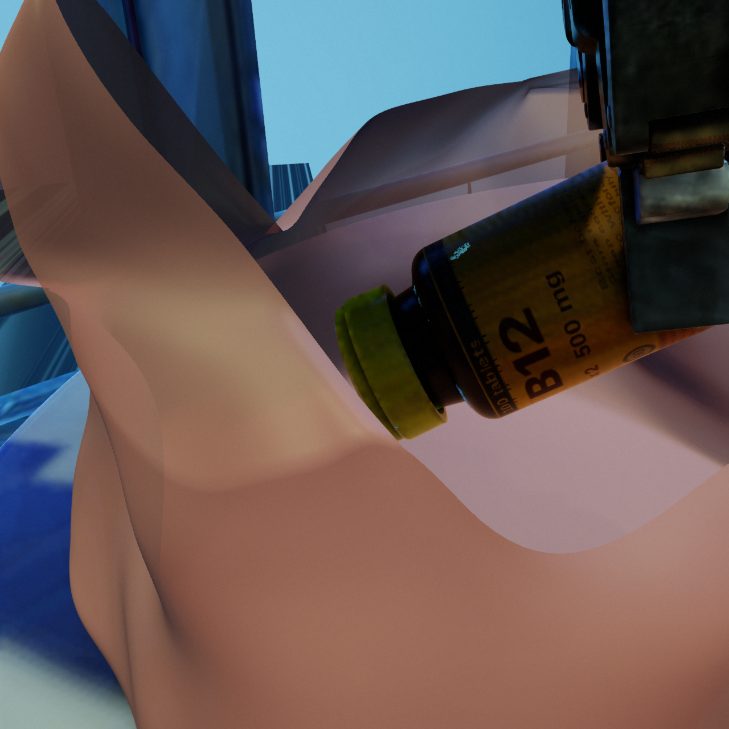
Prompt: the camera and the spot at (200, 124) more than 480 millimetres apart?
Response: yes

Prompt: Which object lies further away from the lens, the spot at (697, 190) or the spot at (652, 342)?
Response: the spot at (652, 342)

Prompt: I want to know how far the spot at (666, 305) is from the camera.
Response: roughly 186 millimetres

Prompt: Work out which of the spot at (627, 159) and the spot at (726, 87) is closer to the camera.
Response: the spot at (726, 87)

